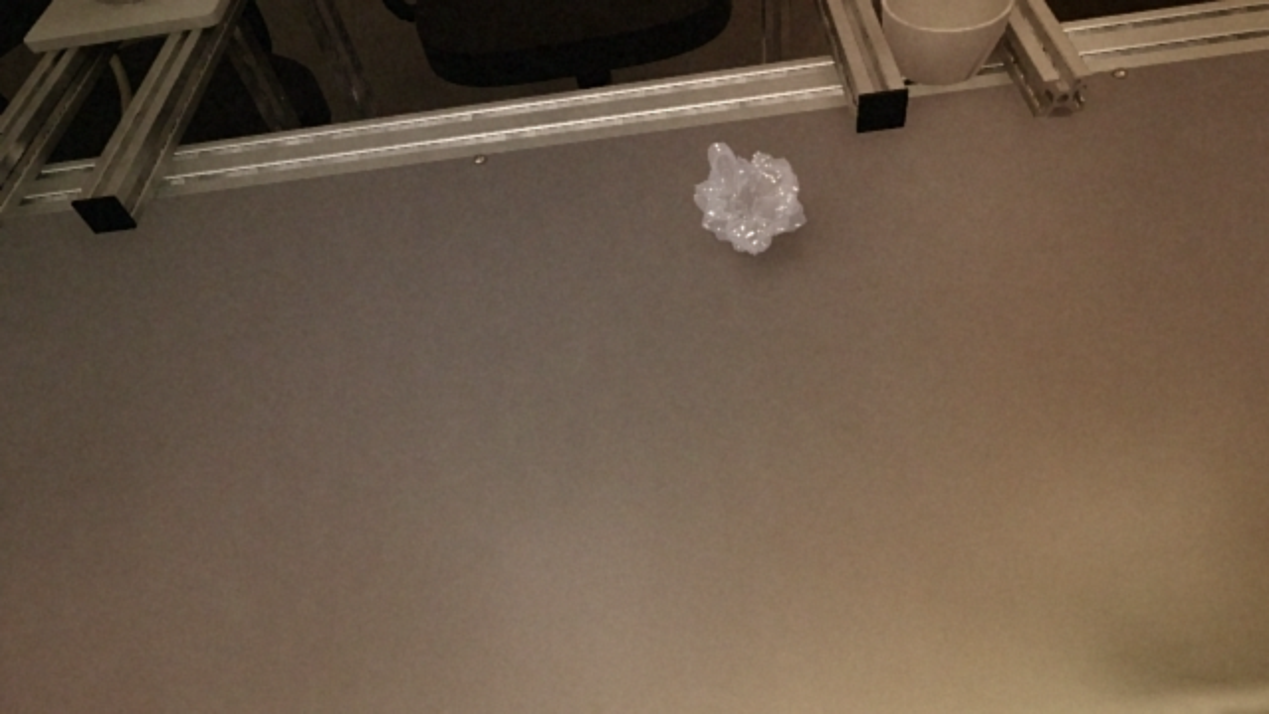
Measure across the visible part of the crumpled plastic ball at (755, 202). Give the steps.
Actual size ≈ 6.7 cm
Edges: (694, 184), (804, 218)
Apparent size = √((804 - 694)² + (218 - 184)²) = 115 px
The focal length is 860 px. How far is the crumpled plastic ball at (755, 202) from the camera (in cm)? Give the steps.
Distance from the camera = focal length × actual size / apparent size = 860 × 6.7 / 115 = 50.1 cm
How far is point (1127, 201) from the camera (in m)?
0.494
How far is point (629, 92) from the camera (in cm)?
63.7
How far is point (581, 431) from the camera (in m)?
0.445
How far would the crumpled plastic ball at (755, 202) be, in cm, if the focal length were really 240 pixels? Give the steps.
Distance from the camera = focal length × actual size / apparent size = 240 × 6.7 / 115 = 14.0 cm
